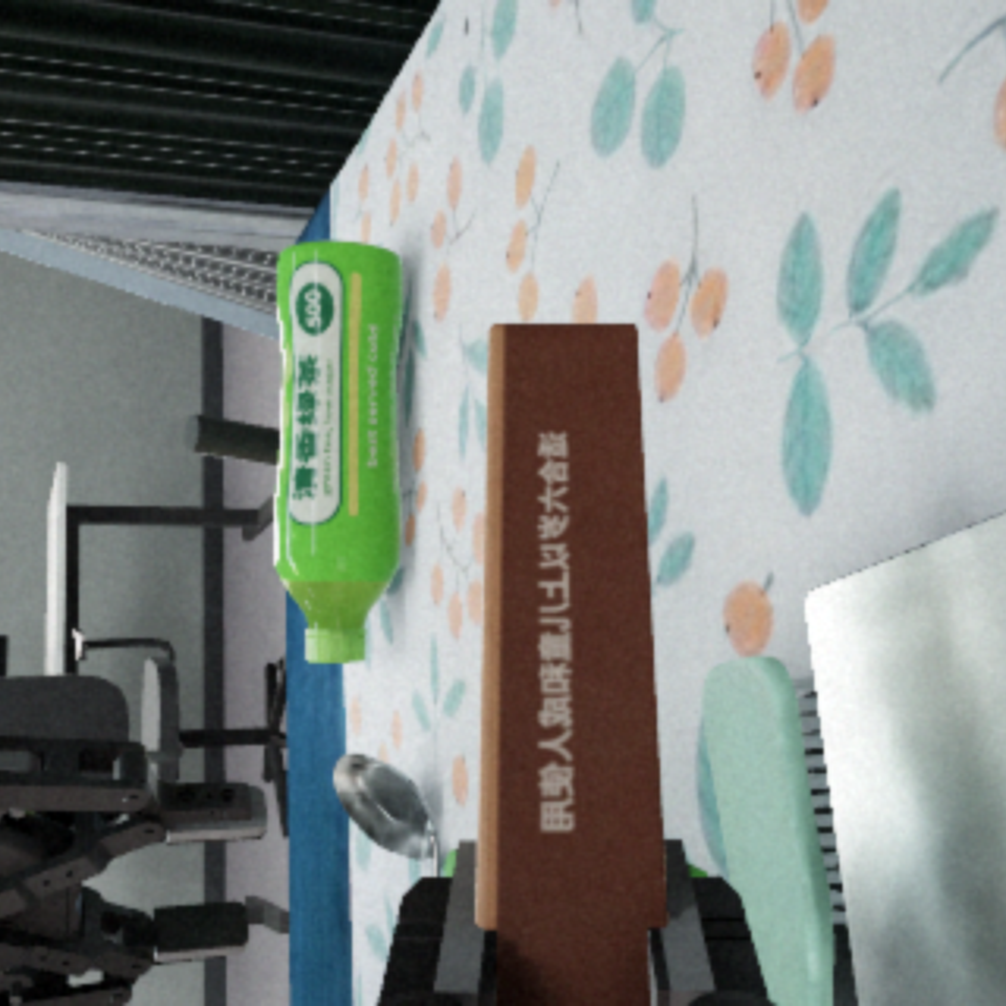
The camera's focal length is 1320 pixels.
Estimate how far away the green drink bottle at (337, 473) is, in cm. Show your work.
True size: about 19.2 cm
Opposite edges: (337, 238), (337, 627)
Size in pixels = 627 - 238 = 389 px
Distance from the camera = focal length * true size / size in pixels = 1320 * 19.2 / 389 = 65.2 cm
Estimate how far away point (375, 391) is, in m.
0.656
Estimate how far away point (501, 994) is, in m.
0.156
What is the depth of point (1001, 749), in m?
0.243
